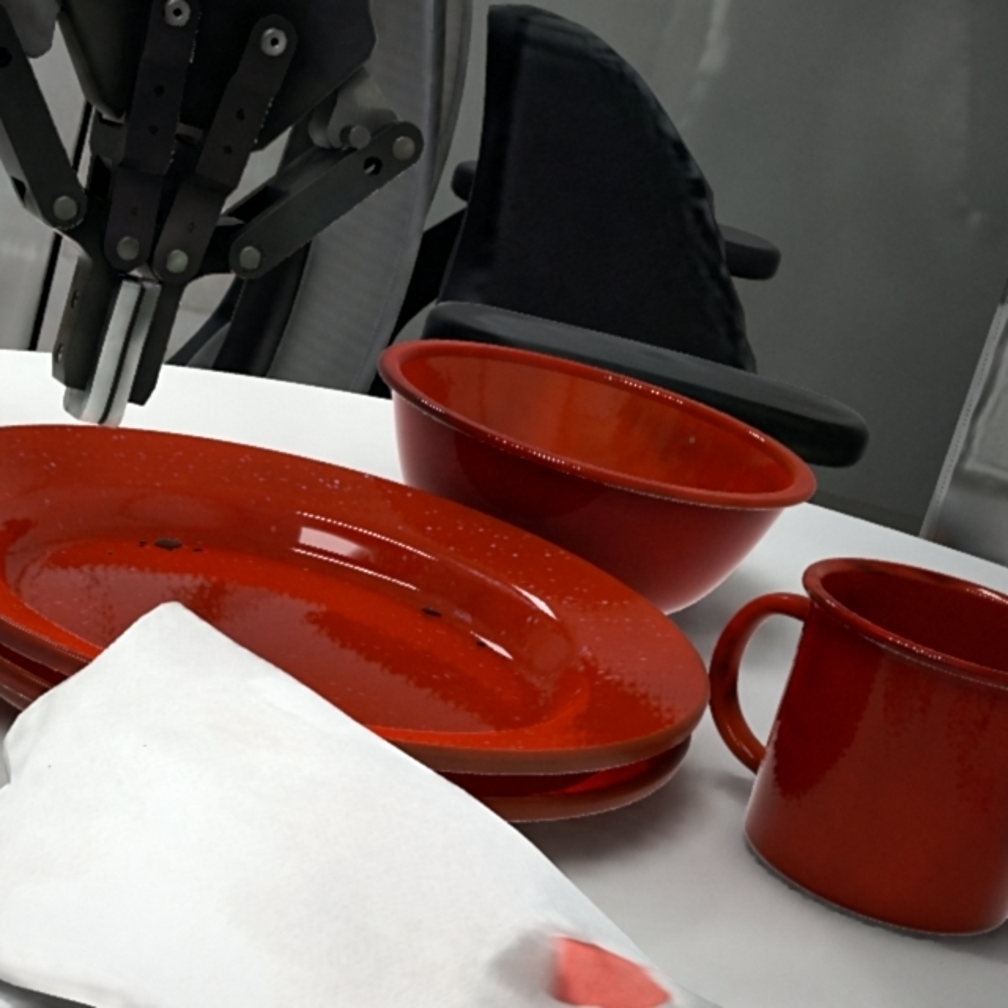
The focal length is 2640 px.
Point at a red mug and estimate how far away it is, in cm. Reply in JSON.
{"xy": [865, 733], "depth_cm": 72.7}
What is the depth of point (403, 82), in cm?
150.4
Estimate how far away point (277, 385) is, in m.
1.147
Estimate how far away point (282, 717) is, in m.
0.602
